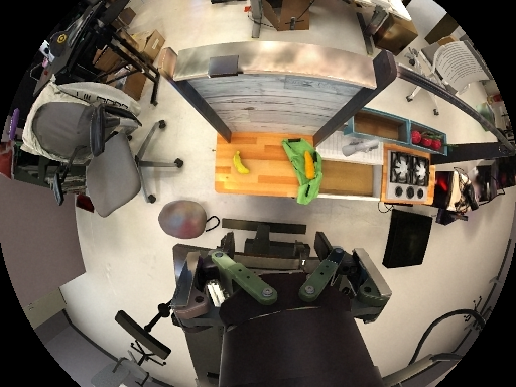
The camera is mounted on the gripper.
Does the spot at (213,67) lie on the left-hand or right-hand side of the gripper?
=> left
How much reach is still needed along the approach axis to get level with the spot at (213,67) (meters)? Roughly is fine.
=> roughly 0.09 m
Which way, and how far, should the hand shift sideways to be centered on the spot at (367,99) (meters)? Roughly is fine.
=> right 0.17 m
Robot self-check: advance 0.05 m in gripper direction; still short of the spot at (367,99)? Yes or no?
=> yes
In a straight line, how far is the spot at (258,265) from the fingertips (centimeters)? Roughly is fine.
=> roughly 40 cm
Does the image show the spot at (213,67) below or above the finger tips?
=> above
